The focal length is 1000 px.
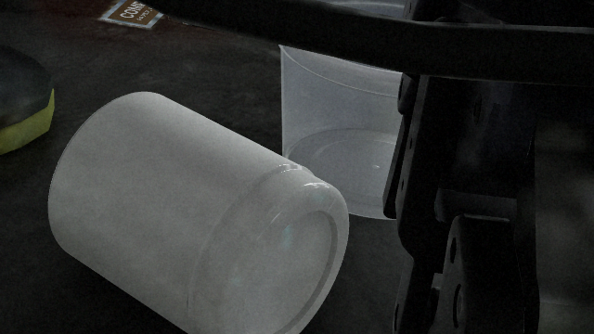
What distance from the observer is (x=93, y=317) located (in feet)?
1.19

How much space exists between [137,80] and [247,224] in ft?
0.81

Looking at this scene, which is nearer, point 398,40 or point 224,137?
point 398,40

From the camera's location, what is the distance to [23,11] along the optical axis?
0.61m

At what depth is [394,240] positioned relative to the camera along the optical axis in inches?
16.84

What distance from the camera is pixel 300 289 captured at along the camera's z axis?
1.151 feet

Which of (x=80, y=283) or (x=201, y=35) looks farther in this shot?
(x=201, y=35)

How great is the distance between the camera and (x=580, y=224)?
0.462ft

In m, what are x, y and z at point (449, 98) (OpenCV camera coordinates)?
(0.025, -0.011, 0.166)

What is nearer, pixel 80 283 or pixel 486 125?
pixel 486 125

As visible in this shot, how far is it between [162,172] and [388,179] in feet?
0.32

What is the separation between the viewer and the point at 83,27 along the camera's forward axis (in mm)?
595

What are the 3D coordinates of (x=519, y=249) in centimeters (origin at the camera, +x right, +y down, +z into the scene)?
(3.3, 1.2, 14.9)

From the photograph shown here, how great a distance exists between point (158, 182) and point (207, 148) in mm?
20

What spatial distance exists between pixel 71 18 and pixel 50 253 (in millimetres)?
249

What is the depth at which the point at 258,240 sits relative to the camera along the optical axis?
12.28 inches

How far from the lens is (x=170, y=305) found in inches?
13.00
